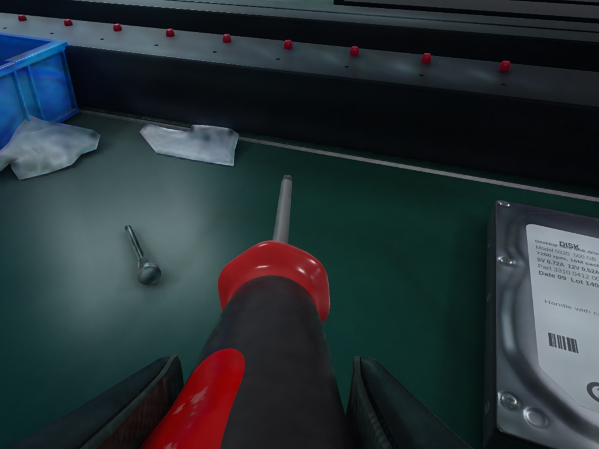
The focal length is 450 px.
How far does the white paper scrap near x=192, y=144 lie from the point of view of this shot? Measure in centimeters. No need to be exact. 34 cm
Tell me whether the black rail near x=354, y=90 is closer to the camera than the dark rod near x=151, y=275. no
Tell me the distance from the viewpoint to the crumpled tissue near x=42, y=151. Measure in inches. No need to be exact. 12 in
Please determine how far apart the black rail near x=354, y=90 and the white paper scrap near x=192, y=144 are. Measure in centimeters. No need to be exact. 12 cm
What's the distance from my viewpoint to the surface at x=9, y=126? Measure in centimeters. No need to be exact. 33 cm
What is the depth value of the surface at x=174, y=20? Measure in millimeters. 465 mm
